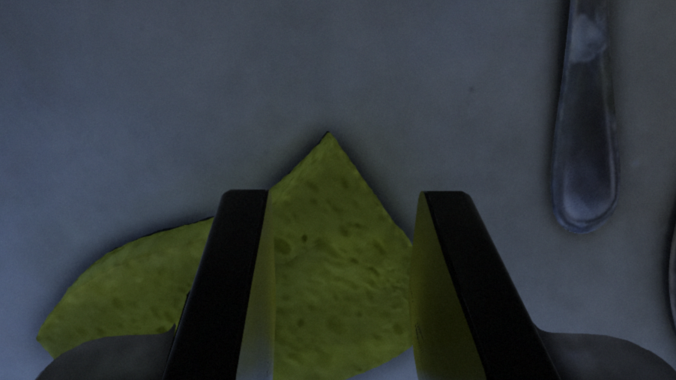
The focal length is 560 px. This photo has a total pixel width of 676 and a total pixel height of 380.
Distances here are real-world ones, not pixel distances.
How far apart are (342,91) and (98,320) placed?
0.348 ft

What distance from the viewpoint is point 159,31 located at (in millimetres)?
168

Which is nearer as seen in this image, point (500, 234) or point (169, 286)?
point (169, 286)

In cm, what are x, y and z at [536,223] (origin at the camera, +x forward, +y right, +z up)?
(20.1, 7.1, -1.2)

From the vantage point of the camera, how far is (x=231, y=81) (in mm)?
175

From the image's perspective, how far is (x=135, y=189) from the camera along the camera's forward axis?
7.22 inches

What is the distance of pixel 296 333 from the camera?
18.3 centimetres

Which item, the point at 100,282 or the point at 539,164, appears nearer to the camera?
the point at 100,282

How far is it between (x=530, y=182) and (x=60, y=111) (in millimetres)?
157

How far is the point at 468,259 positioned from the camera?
0.062m

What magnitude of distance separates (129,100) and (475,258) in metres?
0.143

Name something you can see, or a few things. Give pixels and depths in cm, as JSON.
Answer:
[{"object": "silver fork", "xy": [578, 138], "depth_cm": 18.7}]

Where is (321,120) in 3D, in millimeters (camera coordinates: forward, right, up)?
(182, -6, 23)

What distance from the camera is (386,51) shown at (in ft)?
0.580

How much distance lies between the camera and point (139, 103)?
17.5cm

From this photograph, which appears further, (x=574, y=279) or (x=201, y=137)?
(x=574, y=279)

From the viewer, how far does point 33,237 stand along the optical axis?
18.5 cm

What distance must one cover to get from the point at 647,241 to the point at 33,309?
0.223 metres
